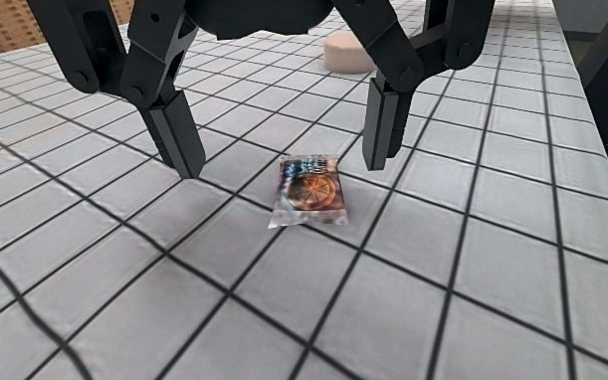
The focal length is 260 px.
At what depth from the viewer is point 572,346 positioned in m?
0.090

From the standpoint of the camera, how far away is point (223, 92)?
0.260 m

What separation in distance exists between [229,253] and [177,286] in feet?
0.083

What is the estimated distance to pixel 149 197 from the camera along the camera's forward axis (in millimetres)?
149

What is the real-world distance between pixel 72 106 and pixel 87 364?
0.256 metres

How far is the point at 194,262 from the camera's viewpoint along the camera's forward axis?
0.116m

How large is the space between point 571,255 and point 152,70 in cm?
18.8

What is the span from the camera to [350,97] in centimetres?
24.3

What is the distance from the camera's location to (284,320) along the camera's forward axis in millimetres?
97

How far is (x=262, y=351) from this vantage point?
0.089m

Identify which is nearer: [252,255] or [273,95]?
[252,255]

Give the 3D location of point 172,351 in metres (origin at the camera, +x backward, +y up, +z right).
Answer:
(-0.089, -0.058, -0.048)

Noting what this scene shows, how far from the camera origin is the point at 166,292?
0.105 meters

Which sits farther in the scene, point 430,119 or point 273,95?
point 273,95

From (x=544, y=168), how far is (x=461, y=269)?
103 millimetres

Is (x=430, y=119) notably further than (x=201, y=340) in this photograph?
Yes

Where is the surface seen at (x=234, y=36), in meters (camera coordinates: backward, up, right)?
(-0.090, 0.051, -0.024)

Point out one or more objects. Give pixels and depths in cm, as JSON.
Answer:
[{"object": "dark brown wrapped candy", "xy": [297, 199], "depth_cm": 13.7}]
